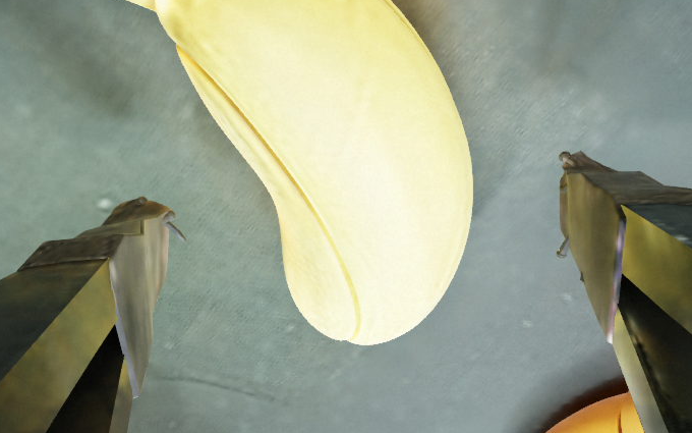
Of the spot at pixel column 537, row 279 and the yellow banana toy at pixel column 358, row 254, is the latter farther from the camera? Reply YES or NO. NO
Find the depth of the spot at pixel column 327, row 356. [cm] 21.5
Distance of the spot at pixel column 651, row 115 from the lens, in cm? 16.7
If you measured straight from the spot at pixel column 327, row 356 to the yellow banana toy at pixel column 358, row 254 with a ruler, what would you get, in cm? 8.2
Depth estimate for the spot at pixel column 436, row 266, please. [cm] 14.6
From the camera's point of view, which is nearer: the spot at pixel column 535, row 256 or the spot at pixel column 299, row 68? spot at pixel column 299, row 68
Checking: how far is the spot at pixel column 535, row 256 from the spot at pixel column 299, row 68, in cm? 9.3
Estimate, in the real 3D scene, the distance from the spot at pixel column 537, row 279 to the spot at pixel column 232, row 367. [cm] 7.5
